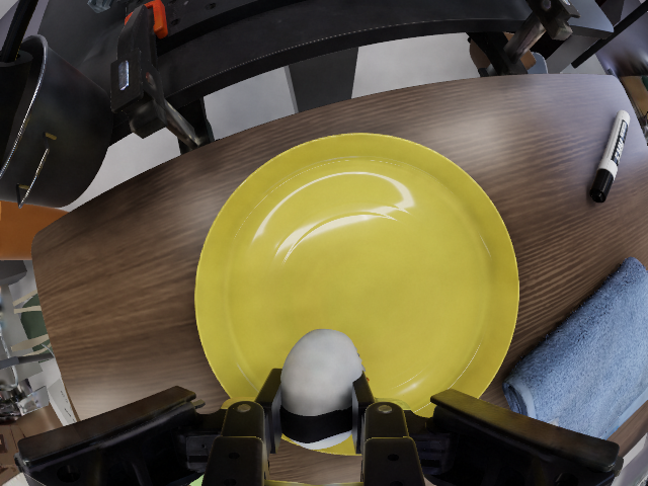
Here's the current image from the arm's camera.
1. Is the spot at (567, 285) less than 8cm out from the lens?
no
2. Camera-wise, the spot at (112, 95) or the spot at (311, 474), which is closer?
spot at (112, 95)
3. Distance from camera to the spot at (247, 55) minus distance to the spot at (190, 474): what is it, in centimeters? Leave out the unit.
7.7
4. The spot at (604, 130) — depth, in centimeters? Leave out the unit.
17.3
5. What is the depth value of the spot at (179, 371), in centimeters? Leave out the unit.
16.6
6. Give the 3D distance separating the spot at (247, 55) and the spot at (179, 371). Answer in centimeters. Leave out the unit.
20.0
